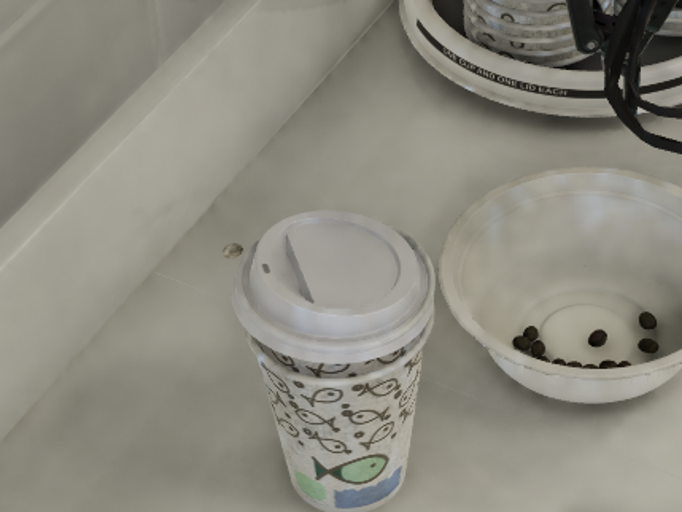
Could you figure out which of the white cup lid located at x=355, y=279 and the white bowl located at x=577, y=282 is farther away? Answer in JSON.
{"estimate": "white bowl"}
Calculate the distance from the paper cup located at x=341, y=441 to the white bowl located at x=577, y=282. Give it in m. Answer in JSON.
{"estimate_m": 0.215}
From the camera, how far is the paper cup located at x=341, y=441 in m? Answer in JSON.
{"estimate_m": 0.880}
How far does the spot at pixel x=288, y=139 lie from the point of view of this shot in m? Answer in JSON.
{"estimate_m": 1.138}
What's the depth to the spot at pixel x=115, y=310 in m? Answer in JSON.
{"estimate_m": 1.038}
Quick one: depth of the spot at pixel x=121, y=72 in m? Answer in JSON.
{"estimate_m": 0.992}
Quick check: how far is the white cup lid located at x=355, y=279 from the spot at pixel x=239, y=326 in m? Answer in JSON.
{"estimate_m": 0.193}
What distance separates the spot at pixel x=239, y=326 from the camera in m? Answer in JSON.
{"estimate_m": 1.026}
